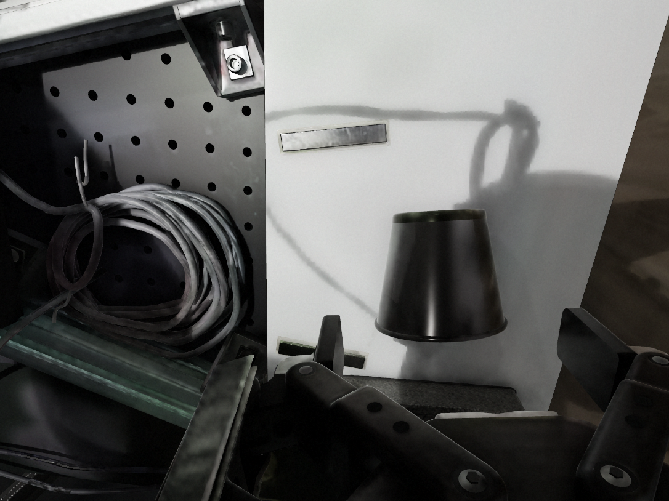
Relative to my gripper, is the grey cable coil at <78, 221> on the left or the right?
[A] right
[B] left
B
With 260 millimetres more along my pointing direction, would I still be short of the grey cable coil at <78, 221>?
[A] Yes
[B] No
B
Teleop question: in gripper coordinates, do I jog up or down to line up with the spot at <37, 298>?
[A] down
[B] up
A
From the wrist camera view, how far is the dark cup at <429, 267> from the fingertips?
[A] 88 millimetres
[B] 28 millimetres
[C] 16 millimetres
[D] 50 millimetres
B
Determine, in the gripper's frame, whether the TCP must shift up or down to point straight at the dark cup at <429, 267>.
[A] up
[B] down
A
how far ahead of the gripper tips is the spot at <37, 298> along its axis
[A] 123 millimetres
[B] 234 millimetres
A
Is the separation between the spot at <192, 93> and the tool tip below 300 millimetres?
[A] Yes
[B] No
A
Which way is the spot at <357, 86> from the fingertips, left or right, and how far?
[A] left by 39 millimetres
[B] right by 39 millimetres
A
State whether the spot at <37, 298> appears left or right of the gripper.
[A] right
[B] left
B
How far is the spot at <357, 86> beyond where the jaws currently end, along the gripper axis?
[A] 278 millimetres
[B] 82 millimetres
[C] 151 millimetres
B
